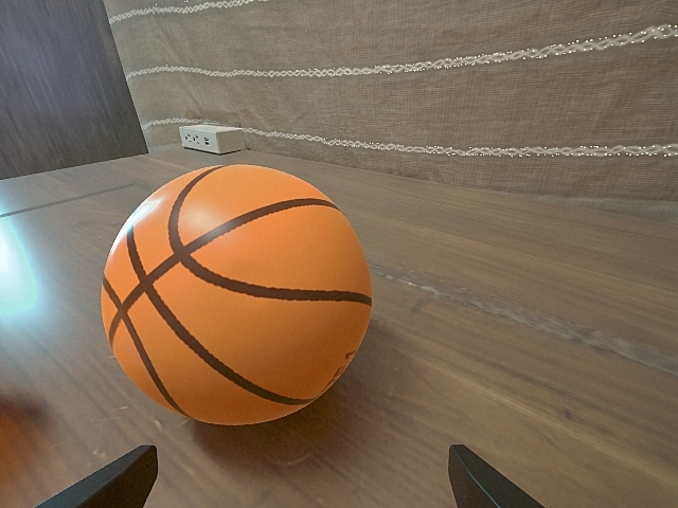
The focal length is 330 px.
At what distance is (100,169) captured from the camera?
600 mm

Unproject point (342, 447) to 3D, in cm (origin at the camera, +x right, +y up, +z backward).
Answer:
(0.2, -8.9, -15.0)

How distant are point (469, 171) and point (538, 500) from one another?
41.7 centimetres

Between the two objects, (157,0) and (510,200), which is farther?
(157,0)

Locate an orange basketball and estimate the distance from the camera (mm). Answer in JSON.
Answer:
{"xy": [260, 305], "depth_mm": 107}

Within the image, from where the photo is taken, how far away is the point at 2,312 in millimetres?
240

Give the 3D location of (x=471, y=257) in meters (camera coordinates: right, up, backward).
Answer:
(0.122, -0.003, -0.301)

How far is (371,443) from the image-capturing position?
152 mm

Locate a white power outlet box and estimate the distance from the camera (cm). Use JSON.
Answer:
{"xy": [221, 138], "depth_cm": 68.0}

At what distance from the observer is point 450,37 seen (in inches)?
16.16

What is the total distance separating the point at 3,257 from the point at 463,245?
0.444 m

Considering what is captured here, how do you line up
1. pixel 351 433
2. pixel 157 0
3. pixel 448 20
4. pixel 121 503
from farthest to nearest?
1. pixel 157 0
2. pixel 448 20
3. pixel 351 433
4. pixel 121 503

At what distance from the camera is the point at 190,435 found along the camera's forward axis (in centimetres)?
15.6

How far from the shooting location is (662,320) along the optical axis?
0.223 m

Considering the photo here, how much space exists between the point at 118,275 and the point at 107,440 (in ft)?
0.316

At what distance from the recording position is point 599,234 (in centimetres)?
33.9

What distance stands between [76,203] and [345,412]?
0.476 metres

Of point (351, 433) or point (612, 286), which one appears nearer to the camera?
point (351, 433)

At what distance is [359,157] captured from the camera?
564mm
